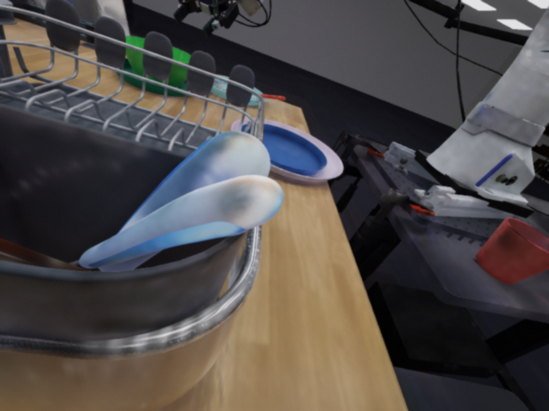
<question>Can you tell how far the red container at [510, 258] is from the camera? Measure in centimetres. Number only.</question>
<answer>36.0</answer>
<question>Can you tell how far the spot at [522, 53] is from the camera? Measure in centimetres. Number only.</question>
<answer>43.2</answer>
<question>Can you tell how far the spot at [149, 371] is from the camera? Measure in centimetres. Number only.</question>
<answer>7.8</answer>
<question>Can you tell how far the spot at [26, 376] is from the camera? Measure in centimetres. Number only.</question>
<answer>7.1</answer>
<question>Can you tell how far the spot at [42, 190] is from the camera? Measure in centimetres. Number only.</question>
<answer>10.0</answer>
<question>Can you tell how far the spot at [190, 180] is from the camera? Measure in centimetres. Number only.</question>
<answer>8.1</answer>
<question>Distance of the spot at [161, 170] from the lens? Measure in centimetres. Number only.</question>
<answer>9.7</answer>
